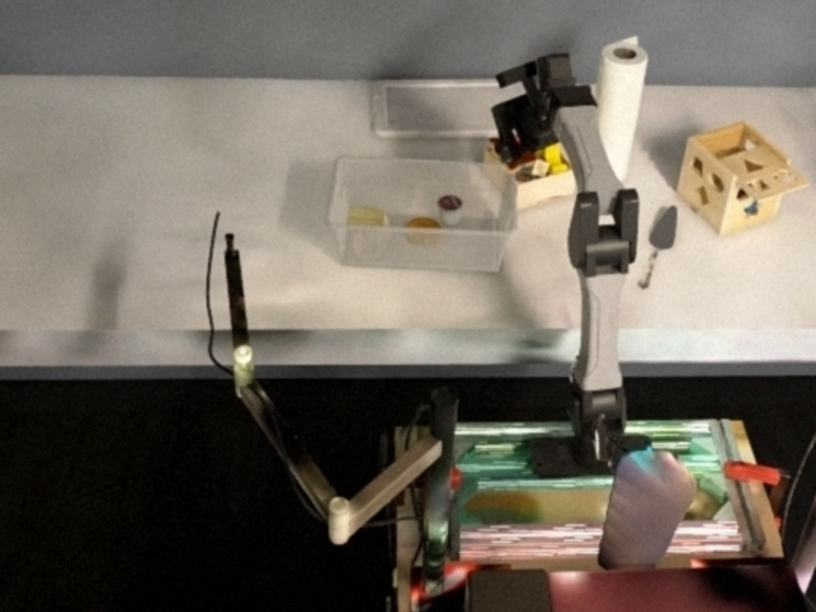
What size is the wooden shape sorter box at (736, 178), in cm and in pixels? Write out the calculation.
Physical size ≈ 23.0 cm
Edge pixels: (693, 135), (774, 216)
Apparent size = √((774 − 693)² + (216 − 135)²) = 115 px
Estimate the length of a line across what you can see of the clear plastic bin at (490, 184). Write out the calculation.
Physical size ≈ 33.8 cm
Edge pixels: (326, 209), (517, 218)
Apparent size = √((517 − 326)² + (218 − 209)²) = 191 px
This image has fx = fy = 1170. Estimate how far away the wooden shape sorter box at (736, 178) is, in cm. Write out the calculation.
Distance from the camera = focal length × physical size ÷ apparent size = 1170 × 23.0 ÷ 115 = 234.0 cm
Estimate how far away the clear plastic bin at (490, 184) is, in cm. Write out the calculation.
Distance from the camera = focal length × physical size ÷ apparent size = 1170 × 33.8 ÷ 191 = 207.0 cm
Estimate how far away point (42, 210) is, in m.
2.180
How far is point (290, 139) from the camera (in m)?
2.403
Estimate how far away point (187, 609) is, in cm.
269.9
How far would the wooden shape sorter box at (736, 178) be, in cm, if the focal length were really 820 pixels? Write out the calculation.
Distance from the camera = focal length × physical size ÷ apparent size = 820 × 23.0 ÷ 115 = 164.0 cm
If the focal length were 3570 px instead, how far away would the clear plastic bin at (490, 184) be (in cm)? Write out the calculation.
Distance from the camera = focal length × physical size ÷ apparent size = 3570 × 33.8 ÷ 191 = 631.8 cm
